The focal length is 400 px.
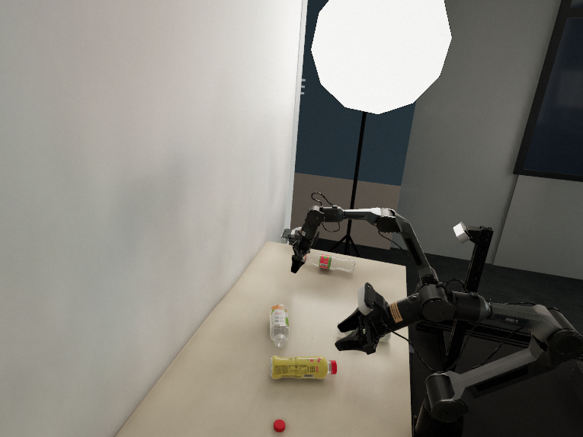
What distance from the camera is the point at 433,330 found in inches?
59.18

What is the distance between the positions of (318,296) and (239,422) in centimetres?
66.6

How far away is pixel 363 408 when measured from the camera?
1.094 m

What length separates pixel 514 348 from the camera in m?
1.418

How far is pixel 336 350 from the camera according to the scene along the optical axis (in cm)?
130.6

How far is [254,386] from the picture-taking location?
113.2 cm

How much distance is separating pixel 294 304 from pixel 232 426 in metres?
0.593

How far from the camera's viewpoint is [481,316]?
832 mm

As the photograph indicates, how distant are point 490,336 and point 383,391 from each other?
1.810 feet

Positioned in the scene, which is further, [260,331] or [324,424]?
[260,331]

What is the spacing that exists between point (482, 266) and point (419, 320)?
0.365 meters

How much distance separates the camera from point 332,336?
1.374 m

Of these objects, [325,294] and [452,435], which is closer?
[452,435]

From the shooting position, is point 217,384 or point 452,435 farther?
point 217,384

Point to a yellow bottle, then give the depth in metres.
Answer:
(306,363), 1.153 metres

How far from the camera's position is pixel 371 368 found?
4.080 ft

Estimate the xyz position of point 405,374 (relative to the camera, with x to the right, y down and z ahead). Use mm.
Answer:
(343, 476, 1229)

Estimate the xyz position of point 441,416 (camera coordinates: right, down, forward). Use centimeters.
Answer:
(33.5, 44.5, 91.2)
